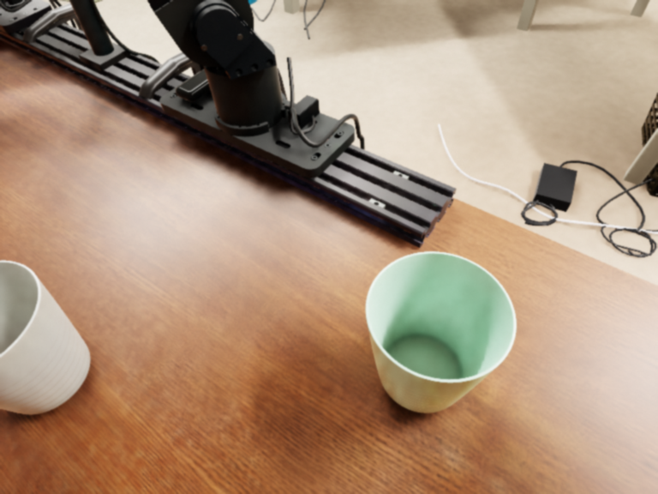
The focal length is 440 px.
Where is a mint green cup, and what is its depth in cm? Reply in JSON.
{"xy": [444, 304], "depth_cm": 27.9}
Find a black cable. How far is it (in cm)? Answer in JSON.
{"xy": [130, 51], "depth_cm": 52.2}
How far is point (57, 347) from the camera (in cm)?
26.1
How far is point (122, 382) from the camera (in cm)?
30.0
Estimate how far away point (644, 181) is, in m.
1.394
